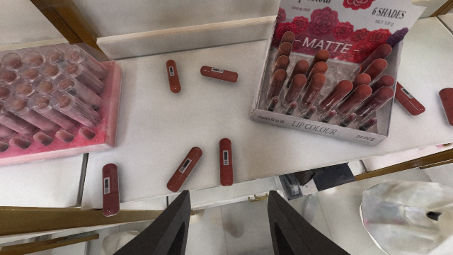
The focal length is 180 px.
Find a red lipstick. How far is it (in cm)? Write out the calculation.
Position in the image: (325, 102)
Edge pixels: (321, 108), (350, 81)
Apparent size = √((350 − 321)² + (108 − 81)²) = 40 px
Actual size ≈ 6.5 cm
Distance from the camera = focal length × actual size ÷ apparent size = 180 × 6.5 ÷ 40 = 29.2 cm
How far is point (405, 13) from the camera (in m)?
0.287
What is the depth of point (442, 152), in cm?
48.1
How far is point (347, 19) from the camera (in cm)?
30.7
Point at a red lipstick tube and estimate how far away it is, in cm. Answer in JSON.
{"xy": [402, 96], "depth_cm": 34.6}
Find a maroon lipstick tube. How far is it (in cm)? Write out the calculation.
Position in the image: (111, 199)
Edge pixels: (110, 163), (111, 215)
Apparent size = √((111 − 110)² + (215 − 163)²) = 52 px
Actual size ≈ 7.9 cm
Distance from the camera = focal length × actual size ÷ apparent size = 180 × 7.9 ÷ 52 = 27.3 cm
